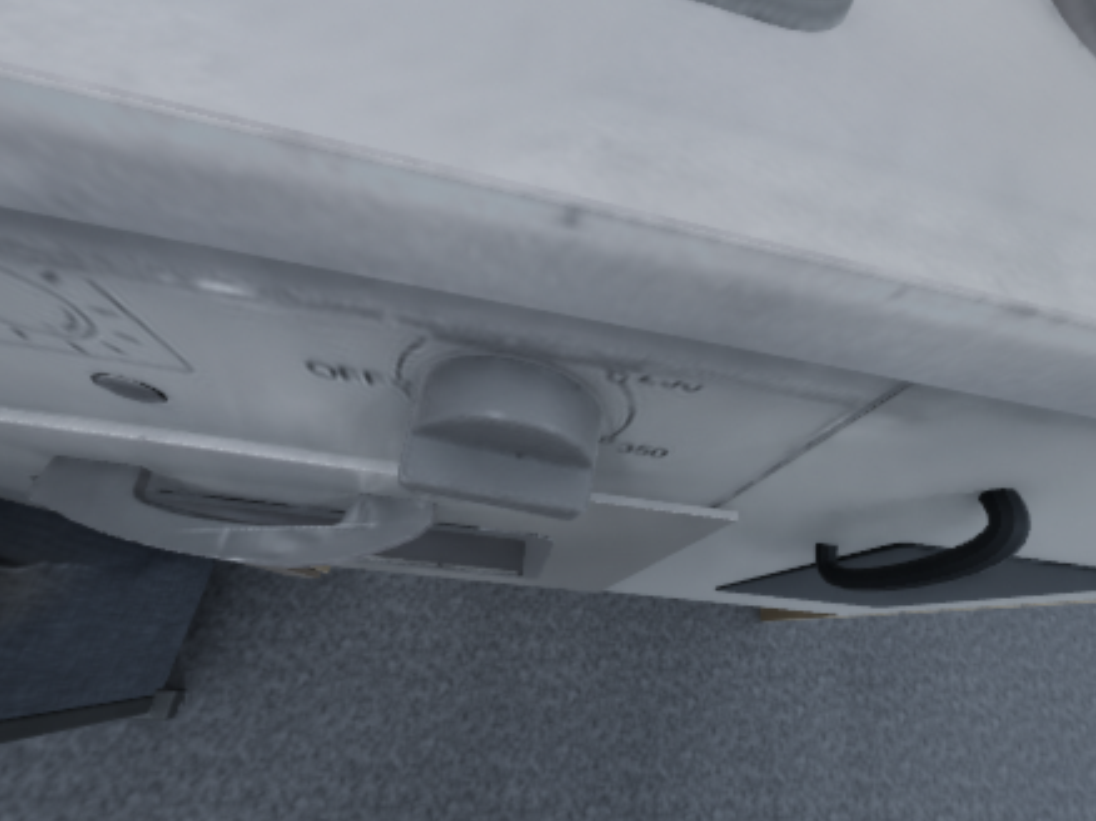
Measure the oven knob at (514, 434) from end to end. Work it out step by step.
Real span: about 3.6 cm
Endpoints: (410, 417), (597, 449)
Span in pixels = sqrt((597 - 410)^2 + (449 - 417)^2) = 190 px
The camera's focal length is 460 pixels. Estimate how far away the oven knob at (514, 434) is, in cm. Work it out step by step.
Distance from the camera = focal length * real span / span in pixels = 460 * 3.6 / 190 = 8.7 cm
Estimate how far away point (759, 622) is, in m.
0.682
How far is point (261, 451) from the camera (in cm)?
14.1
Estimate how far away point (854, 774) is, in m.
0.629
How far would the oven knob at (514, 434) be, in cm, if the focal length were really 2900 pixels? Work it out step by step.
Distance from the camera = focal length * real span / span in pixels = 2900 * 3.6 / 190 = 54.9 cm
